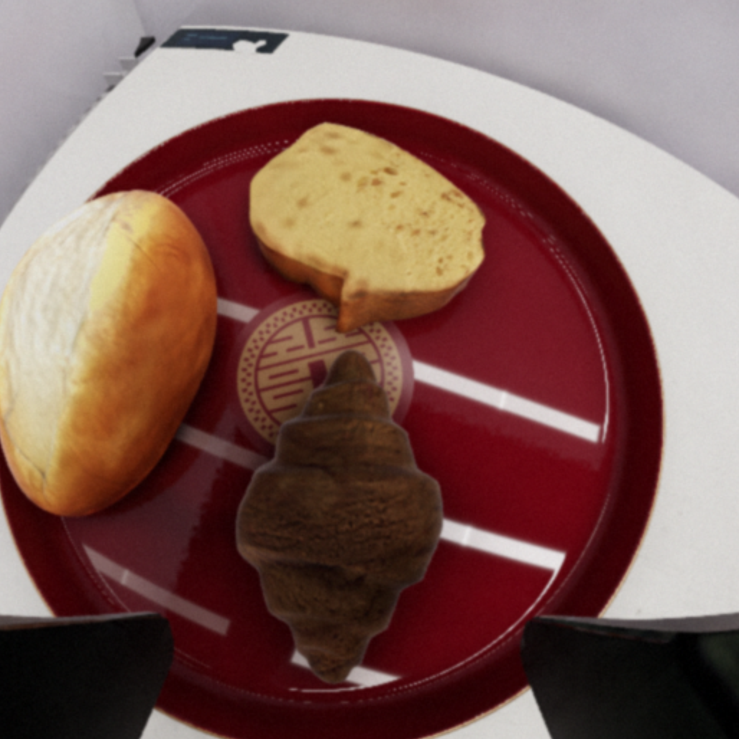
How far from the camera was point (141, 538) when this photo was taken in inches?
6.14

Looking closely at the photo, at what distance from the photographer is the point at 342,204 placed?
0.603 feet

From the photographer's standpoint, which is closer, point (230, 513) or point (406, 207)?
point (230, 513)

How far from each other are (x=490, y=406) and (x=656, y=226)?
0.590 feet

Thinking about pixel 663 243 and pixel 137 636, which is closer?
pixel 137 636

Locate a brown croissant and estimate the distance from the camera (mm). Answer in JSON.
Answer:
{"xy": [352, 526], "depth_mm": 117}

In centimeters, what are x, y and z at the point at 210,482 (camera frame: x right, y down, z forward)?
(-6.4, 4.6, 16.6)

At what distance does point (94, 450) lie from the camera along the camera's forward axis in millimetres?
127

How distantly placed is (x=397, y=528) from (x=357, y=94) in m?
0.264

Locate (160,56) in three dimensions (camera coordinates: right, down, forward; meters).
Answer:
(-0.168, -0.262, 0.270)

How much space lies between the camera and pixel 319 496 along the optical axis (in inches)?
4.71

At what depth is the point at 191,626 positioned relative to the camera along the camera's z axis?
0.479 feet

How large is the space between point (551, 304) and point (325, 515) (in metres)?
0.149

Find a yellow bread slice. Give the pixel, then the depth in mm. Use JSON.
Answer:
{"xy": [380, 232], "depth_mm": 180}

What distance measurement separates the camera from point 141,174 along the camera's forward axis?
7.74 inches

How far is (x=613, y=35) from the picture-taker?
0.219m

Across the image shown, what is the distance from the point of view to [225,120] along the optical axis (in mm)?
202

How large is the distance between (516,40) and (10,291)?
14.17 inches

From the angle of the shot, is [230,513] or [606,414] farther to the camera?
[606,414]
